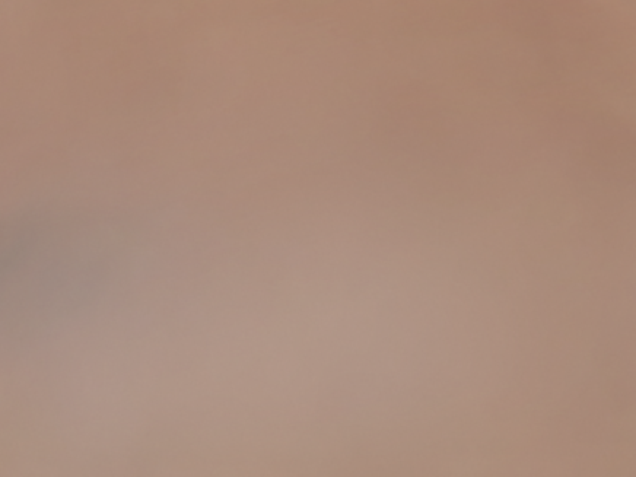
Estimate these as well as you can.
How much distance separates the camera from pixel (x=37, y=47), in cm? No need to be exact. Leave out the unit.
27

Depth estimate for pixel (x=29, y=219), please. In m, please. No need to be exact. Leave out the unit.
0.23

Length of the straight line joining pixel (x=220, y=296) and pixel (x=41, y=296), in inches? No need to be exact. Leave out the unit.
3

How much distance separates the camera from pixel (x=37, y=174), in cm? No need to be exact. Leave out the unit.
24

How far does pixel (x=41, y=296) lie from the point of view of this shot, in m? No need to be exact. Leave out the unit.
0.22

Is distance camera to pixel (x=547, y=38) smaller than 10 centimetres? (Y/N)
N

